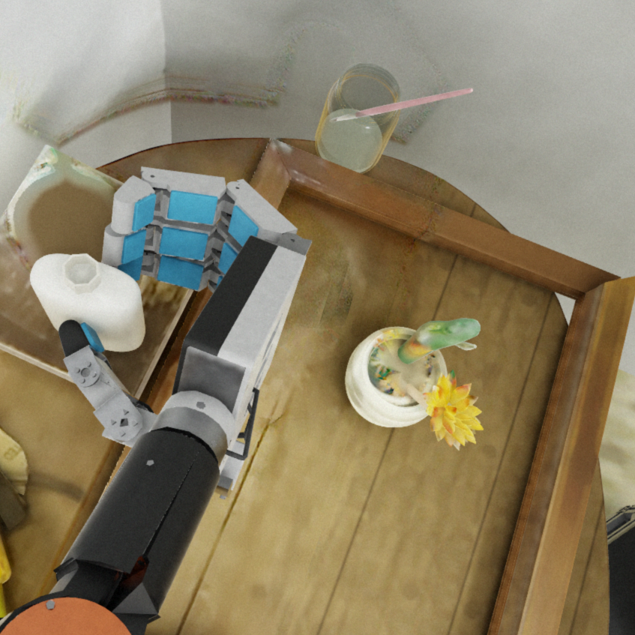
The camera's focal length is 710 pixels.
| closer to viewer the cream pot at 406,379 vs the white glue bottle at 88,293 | white glue bottle |
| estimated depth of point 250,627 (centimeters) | 60.9 |
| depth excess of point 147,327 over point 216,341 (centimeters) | 21.7 |
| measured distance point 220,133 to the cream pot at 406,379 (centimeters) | 91.3 |
